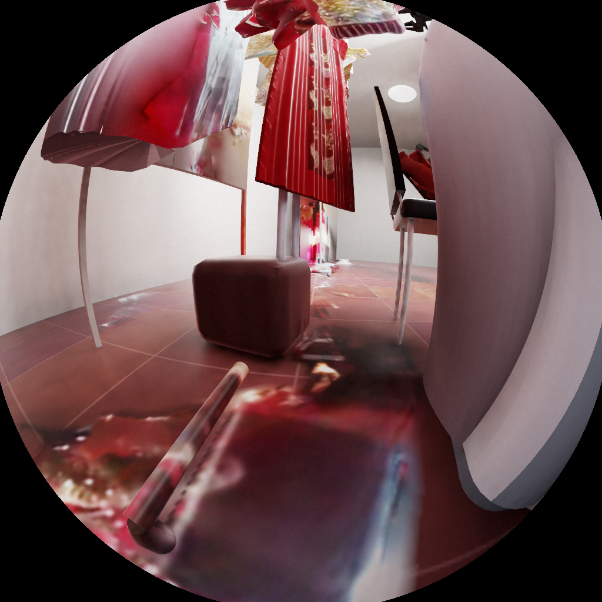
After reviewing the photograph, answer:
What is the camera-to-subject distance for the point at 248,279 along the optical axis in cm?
46.7

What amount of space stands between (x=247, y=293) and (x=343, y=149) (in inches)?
22.59

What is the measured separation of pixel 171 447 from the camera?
0.563 ft

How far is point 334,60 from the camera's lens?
45.7cm

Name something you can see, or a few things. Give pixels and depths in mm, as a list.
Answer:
- red pleated skirt (304, 119): 428 mm
- rounded block (224, 297): 503 mm
- black chair (418, 215): 483 mm

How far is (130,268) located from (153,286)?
0.27m

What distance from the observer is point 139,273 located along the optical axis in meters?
1.31

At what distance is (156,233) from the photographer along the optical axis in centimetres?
140.9

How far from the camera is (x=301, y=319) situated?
1.927ft

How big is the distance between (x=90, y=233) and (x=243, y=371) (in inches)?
58.29

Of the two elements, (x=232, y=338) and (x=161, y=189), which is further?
(x=161, y=189)

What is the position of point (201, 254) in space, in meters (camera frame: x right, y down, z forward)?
(-0.998, -0.468, 1.959)

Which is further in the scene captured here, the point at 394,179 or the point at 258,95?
the point at 258,95

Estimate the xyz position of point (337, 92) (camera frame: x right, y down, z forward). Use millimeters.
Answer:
(135, -764, 515)

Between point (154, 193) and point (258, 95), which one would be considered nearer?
point (258, 95)

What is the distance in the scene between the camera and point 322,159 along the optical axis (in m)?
0.52

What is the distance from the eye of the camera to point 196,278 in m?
0.52

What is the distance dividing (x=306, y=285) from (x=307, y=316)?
0.327 feet
